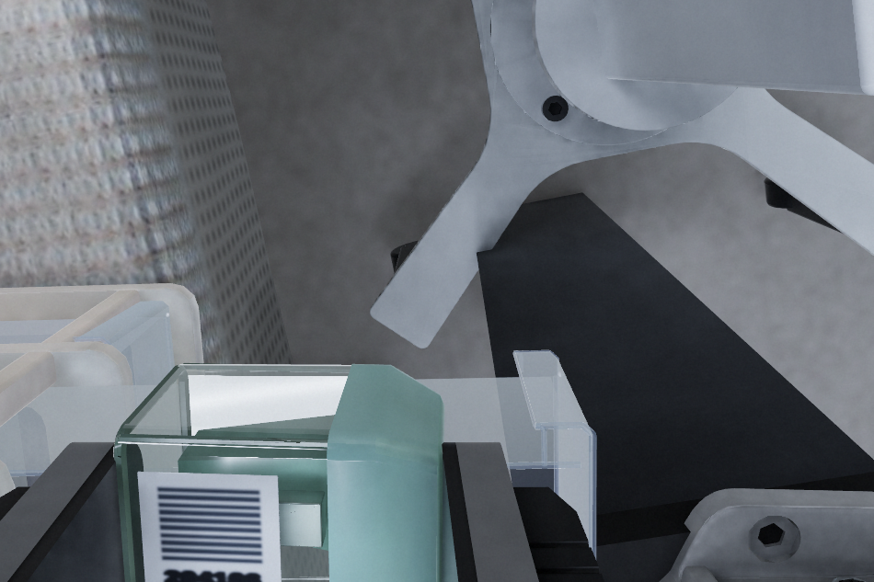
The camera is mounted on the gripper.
<question>is the gripper right of the surface at (23, 63)
(a) No
(b) Yes</question>
<answer>(b)</answer>
<question>is the gripper right of the surface at (741, 426)
(a) Yes
(b) No</question>
<answer>(b)</answer>
<question>is the gripper right of the surface at (726, 326)
(a) No
(b) Yes</question>
<answer>(a)</answer>
<question>How far is the surface at (726, 326) from where the picture was taken?
(a) 325 millimeters
(b) 483 millimeters</question>
<answer>(b)</answer>
<question>What forward distance along the approach axis separates the fingertips from the surface at (23, 63)?
(a) 61 millimeters
(b) 132 millimeters
(c) 194 millimeters
(d) 89 millimeters</question>
<answer>(c)</answer>
<question>Along the tool's pointing axis, how far past the tip is the surface at (741, 426)?
(a) 257 millimeters
(b) 1189 millimeters
(c) 553 millimeters
(d) 2556 millimeters</question>
<answer>(a)</answer>
